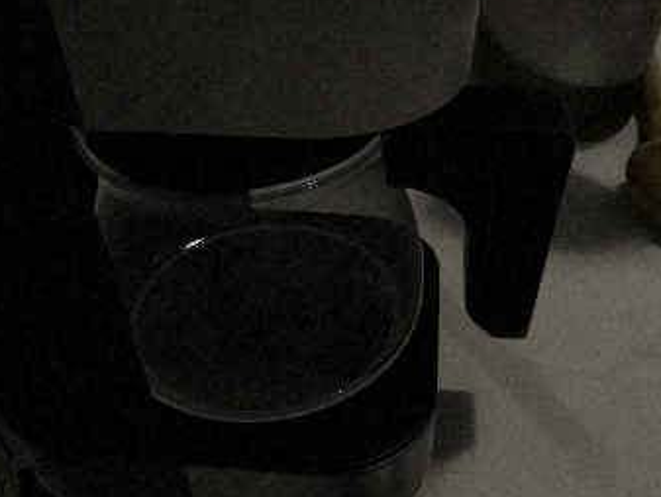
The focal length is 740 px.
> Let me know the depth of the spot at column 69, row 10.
149 mm
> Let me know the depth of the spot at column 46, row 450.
258 mm
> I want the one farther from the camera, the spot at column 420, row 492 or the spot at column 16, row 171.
the spot at column 420, row 492
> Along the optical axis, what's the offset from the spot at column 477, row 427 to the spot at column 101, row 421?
-68 mm
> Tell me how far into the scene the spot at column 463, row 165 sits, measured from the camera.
228 mm
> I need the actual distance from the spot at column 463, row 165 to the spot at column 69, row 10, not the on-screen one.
124 mm
